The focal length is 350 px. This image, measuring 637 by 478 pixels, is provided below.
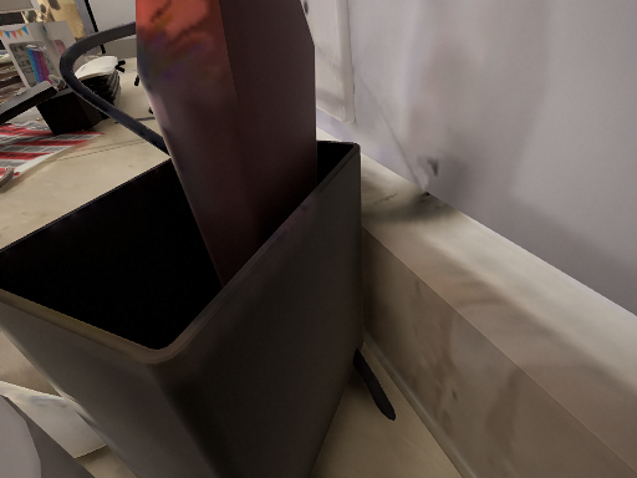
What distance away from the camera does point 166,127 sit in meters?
0.08

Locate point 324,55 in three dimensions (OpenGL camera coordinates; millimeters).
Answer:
(2, 76, -144)

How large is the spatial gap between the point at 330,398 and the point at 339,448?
0.71 inches

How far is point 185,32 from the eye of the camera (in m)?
0.06

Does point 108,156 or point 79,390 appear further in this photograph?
point 108,156

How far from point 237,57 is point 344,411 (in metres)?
0.12

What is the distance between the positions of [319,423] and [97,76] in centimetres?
60.3

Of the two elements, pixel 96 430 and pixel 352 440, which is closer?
pixel 96 430

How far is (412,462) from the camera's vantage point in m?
0.12

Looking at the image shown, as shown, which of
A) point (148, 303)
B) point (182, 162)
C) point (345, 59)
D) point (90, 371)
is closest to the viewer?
point (90, 371)

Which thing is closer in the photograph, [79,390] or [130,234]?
[79,390]

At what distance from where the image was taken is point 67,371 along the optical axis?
0.07 m

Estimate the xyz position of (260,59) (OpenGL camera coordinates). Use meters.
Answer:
(-0.012, 0.036, -0.069)

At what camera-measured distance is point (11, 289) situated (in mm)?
77

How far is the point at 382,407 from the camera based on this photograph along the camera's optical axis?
0.432ft

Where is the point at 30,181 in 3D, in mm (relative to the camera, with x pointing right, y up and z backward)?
(-302, 61, -362)

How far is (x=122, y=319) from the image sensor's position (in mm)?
104

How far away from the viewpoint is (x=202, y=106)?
2.75 inches

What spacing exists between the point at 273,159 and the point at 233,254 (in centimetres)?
3.1

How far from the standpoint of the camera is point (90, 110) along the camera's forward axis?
19.49 inches

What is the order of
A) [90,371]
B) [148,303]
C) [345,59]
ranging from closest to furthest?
[90,371]
[148,303]
[345,59]

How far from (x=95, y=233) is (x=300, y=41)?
0.07m

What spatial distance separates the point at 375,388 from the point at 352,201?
76 mm
